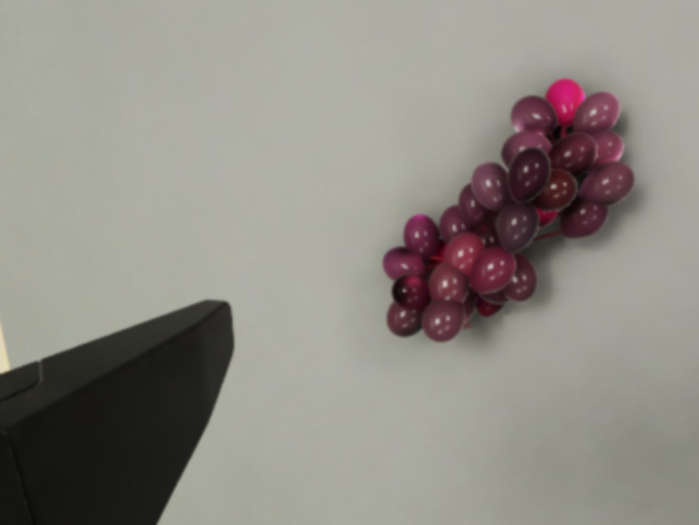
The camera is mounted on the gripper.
Need depth of the dark purple grapes seen at (437, 292) from the camera. In centimetres, please.
~26.2 centimetres

Need depth of the spot at pixel (52, 435) from the camera. In centimetres, please.
~7.0 centimetres

Need depth of the spot at pixel (387, 413) from the camera. In centimetres, please.
~31.4 centimetres

Need depth of the spot at pixel (428, 242) from the camera. In centimetres, please.
~28.0 centimetres

Need depth of the spot at pixel (398, 503) from the camera. In centimetres, please.
~31.0 centimetres

Need depth of the spot at pixel (329, 3) from the camera. In centimetres, please.
~33.4 centimetres

distance camera the spot at pixel (111, 294)
In centimetres, please.
~38.7 centimetres

